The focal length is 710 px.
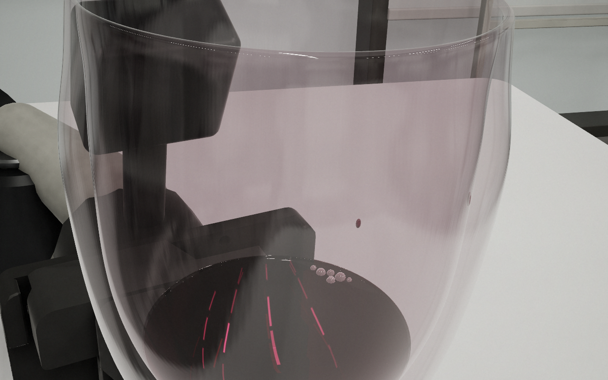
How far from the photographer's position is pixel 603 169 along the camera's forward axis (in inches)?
27.26

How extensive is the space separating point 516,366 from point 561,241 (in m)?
0.169

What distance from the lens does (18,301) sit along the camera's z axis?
201mm

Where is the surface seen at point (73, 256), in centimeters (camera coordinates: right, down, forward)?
(-7.1, 2.0, 21.6)

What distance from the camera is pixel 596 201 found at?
2.070 feet

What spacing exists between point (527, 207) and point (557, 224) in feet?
0.113

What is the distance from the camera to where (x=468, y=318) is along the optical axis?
1.547 feet

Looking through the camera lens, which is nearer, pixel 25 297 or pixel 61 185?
pixel 25 297

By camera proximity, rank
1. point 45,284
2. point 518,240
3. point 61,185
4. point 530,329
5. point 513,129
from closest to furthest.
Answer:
point 45,284 → point 61,185 → point 530,329 → point 518,240 → point 513,129

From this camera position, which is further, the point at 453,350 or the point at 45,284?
the point at 453,350

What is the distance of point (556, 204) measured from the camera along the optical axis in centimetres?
62.4

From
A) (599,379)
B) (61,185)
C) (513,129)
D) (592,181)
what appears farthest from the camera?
(513,129)

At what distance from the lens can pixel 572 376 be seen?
0.423 meters

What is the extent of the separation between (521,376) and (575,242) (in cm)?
18.2

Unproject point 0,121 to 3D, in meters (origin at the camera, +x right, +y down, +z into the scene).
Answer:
(-0.120, -0.027, 0.280)

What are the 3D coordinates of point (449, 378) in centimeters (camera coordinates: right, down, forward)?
(8.6, 11.2, 41.9)

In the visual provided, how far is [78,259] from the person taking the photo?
21.2 centimetres

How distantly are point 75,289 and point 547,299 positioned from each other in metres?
0.379

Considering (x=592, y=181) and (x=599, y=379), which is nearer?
(x=599, y=379)

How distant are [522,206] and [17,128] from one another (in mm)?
457

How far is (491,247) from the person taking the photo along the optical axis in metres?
0.554

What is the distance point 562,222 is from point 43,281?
489mm

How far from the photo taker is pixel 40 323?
0.627ft
